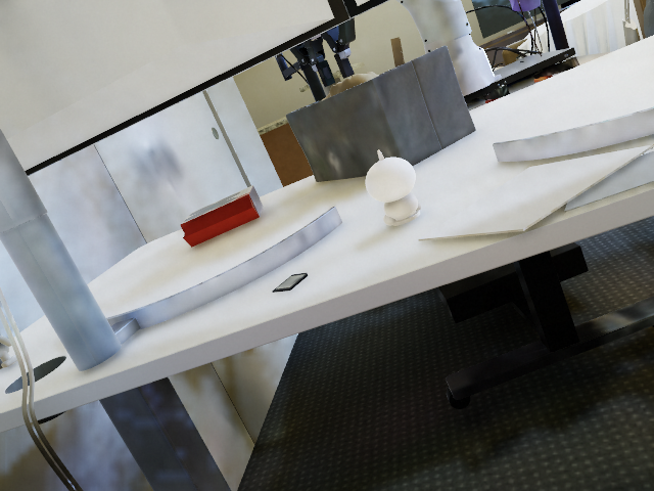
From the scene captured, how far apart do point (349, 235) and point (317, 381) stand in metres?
1.578

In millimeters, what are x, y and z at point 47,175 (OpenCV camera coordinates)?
(-671, -168, 1340)

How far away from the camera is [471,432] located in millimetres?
1457

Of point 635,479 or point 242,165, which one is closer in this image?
point 635,479

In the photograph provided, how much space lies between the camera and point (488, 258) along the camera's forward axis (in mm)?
400

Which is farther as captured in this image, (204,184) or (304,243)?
(204,184)

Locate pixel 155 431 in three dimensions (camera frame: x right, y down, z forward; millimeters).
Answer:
(-276, 300, 902)

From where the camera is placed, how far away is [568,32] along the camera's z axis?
2213 millimetres

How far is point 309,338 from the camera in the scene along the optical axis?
8.103 feet

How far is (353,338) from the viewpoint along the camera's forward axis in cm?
228.2

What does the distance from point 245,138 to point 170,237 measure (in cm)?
165.8

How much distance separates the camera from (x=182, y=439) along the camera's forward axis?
3.074 feet

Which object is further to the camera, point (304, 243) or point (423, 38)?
point (423, 38)

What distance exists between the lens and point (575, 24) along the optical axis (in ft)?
7.233

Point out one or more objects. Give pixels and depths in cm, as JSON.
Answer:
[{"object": "small white figurine", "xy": [399, 174], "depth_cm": 51.3}, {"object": "grey box", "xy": [437, 115], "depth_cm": 79.5}, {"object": "flat grey sheet", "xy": [645, 173], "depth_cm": 39.1}]

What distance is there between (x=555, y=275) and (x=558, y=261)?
34.3cm

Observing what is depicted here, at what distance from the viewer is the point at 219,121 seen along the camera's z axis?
2.513 meters

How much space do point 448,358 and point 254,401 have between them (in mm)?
675
